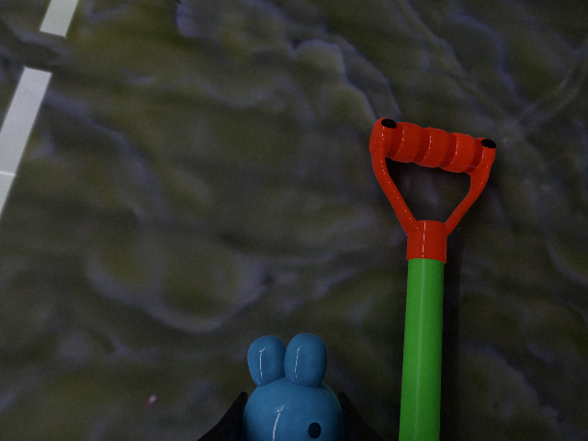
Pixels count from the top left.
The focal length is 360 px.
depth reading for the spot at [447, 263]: 8.8 inches.
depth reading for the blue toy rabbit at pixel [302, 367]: 5.4 inches.
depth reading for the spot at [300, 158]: 8.9 inches.
